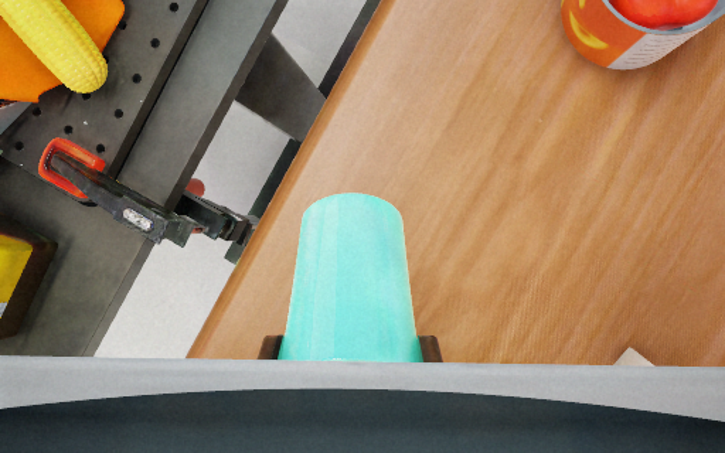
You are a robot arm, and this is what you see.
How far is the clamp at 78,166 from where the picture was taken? about 35.8 centimetres
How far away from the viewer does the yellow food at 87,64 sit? about 34.0 centimetres
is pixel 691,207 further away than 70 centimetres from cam no
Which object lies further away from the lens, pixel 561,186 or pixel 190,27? pixel 190,27
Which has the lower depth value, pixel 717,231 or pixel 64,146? pixel 717,231
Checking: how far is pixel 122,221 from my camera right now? about 33.0 centimetres
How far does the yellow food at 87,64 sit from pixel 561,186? about 28.3 centimetres
